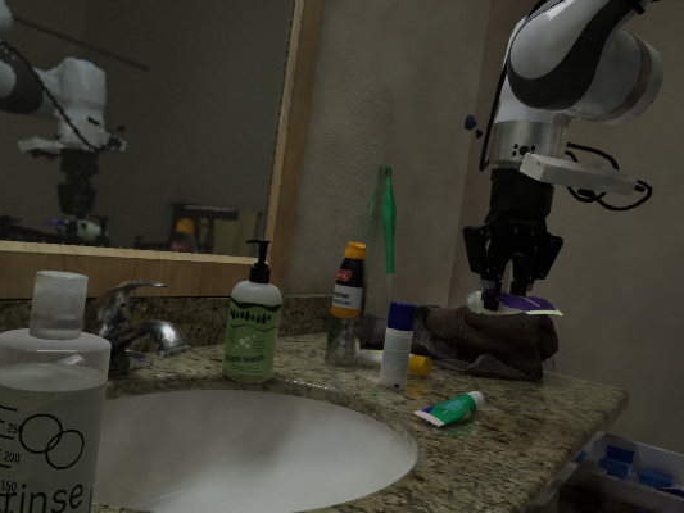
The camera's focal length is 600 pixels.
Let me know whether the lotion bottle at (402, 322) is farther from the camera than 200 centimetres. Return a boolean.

false

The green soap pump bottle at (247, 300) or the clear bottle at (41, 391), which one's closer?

the clear bottle

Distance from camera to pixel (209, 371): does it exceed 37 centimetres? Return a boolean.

true

